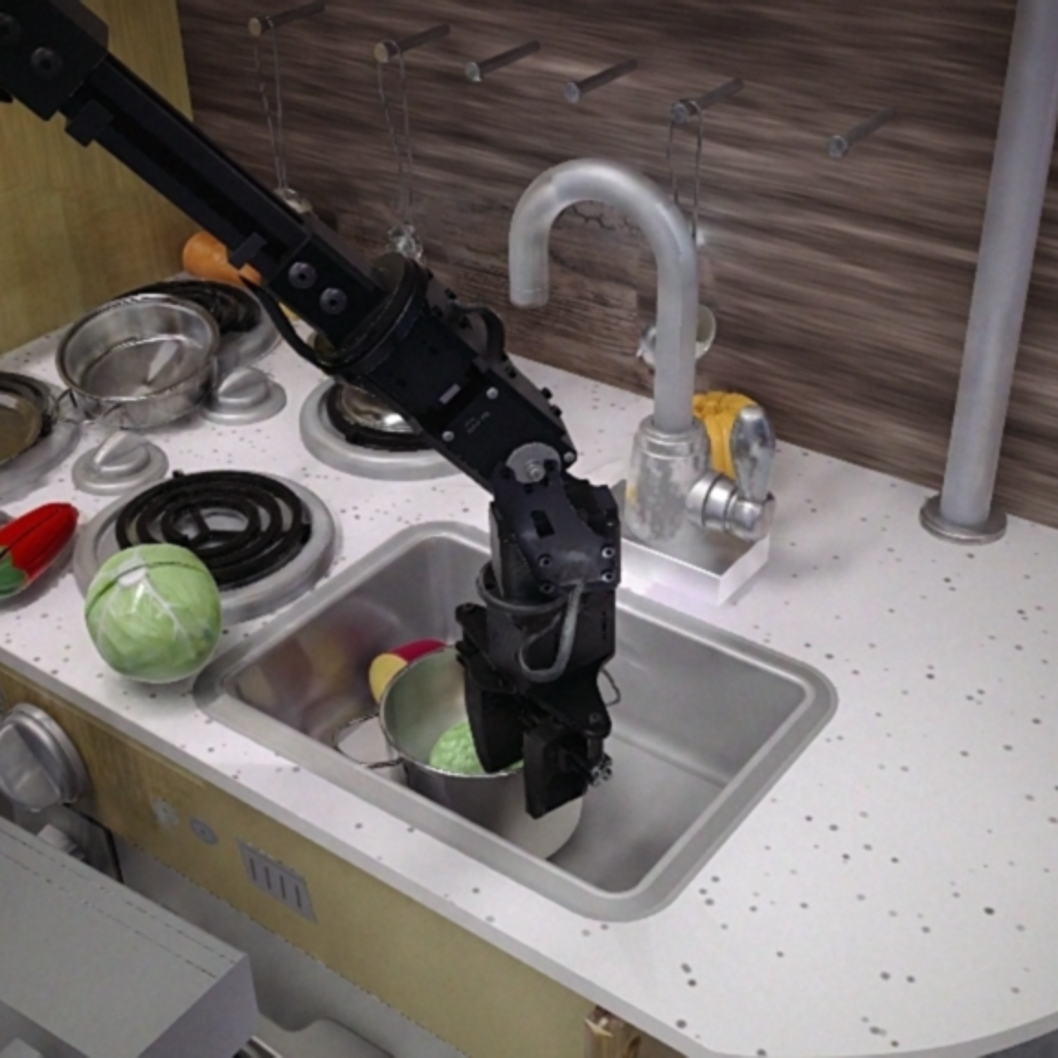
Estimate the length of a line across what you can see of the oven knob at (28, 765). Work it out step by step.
Actual size ≈ 4.7 cm
Edges: (2, 725), (54, 804)
Size in pixels = √((54 - 2)² + (804 - 725)²) = 95 px
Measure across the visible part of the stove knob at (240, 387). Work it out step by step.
Actual size ≈ 3.4 cm
Edges: (211, 392), (265, 383)
Size in pixels = √((265 - 211)² + (392 - 383)²) = 55 px
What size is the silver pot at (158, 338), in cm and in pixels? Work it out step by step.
Actual size ≈ 9.7 cm
Edges: (55, 354), (214, 354)
Size in pixels = 214 - 55 = 159 px
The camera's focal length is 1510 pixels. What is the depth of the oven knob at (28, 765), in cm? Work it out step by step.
Depth = focal length · actual size / size in pixels = 1510 · 4.7 / 95 = 74.7 cm
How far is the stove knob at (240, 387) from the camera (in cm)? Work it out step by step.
Depth = focal length · actual size / size in pixels = 1510 · 3.4 / 55 = 93.3 cm
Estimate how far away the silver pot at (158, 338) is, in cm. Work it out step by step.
Depth = focal length · actual size / size in pixels = 1510 · 9.7 / 159 = 92.1 cm
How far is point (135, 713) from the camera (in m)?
0.677
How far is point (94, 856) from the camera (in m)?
0.778
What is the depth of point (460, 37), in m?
0.871
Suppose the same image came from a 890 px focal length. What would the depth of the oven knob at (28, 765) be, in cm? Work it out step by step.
Depth = focal length · actual size / size in pixels = 890 · 4.7 / 95 = 44.0 cm
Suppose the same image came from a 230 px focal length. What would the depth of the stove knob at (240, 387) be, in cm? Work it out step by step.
Depth = focal length · actual size / size in pixels = 230 · 3.4 / 55 = 14.2 cm
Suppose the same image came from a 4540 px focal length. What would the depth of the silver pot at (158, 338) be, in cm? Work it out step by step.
Depth = focal length · actual size / size in pixels = 4540 · 9.7 / 159 = 277.0 cm
